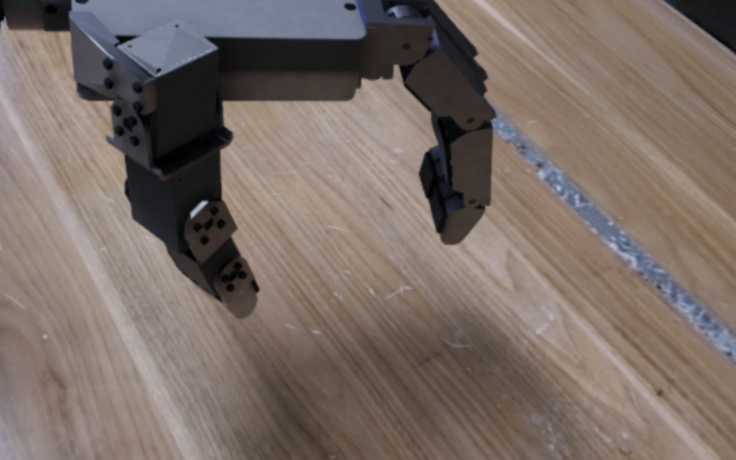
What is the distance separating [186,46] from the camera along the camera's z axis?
1.130ft

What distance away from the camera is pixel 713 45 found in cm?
88.9

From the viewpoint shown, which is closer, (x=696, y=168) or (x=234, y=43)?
(x=234, y=43)

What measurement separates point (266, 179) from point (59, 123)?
17.9cm

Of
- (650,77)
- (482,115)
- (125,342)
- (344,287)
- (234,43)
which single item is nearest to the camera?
(234,43)

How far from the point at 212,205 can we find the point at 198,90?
0.052m

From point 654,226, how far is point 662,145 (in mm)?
99

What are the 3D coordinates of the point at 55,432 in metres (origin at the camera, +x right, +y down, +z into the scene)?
(-0.190, 0.123, 0.554)

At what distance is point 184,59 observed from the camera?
339 millimetres

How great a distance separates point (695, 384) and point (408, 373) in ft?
0.628

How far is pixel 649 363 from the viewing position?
2.054 ft

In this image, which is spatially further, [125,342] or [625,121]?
[625,121]

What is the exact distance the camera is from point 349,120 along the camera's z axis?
77.2 cm

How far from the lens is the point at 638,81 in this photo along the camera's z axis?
2.758 ft

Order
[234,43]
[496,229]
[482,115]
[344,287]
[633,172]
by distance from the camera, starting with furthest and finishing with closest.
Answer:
[633,172] > [496,229] > [344,287] > [482,115] > [234,43]

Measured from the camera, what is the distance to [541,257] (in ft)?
2.245

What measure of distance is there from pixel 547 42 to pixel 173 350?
0.474 meters

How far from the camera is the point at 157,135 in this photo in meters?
0.348

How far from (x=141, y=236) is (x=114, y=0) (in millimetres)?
314

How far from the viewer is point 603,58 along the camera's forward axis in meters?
0.860

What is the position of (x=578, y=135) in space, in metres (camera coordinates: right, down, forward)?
(0.177, -0.080, 0.783)

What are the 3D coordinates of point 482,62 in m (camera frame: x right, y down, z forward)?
(0.104, -0.152, 0.842)

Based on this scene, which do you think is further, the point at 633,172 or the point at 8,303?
the point at 633,172
